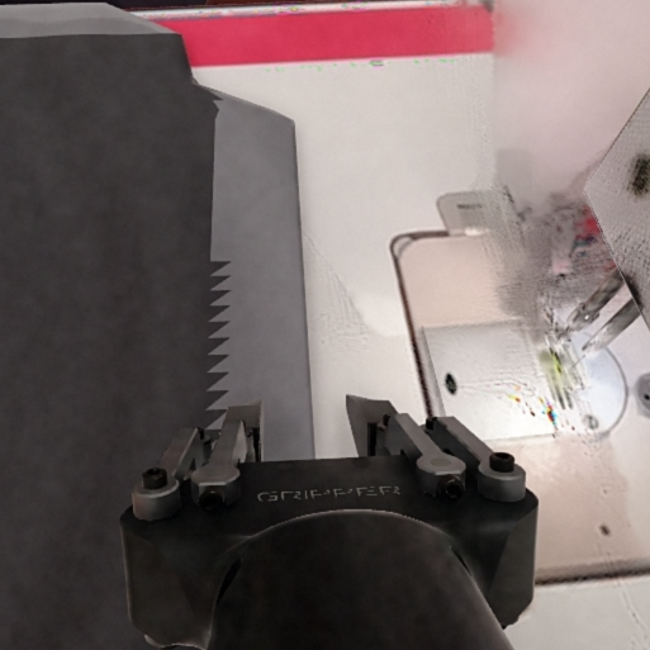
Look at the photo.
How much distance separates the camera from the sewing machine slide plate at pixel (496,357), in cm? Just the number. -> 26.7
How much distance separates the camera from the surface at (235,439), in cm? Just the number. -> 13.9
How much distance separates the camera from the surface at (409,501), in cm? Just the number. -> 11.8
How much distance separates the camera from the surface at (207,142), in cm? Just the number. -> 32.5
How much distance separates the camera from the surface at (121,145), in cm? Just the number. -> 31.9
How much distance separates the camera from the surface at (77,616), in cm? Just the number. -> 19.3
